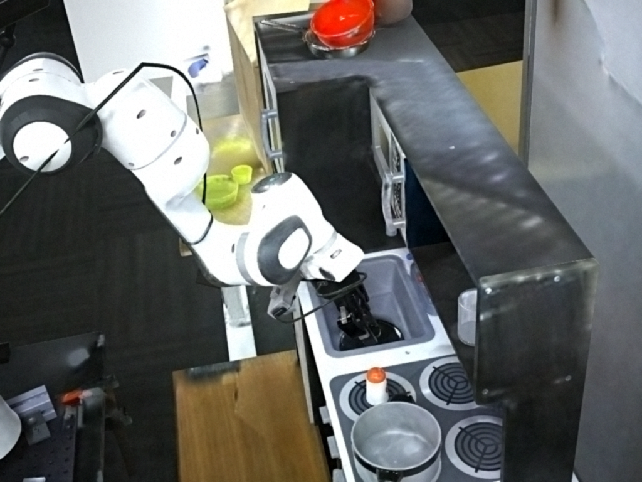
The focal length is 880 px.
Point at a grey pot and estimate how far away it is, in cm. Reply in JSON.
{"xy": [380, 447], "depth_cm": 127.7}
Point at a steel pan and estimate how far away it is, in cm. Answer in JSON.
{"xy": [308, 36], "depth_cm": 155.4}
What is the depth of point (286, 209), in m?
1.348
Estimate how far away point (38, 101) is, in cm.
106.7
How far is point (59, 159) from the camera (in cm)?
108.5
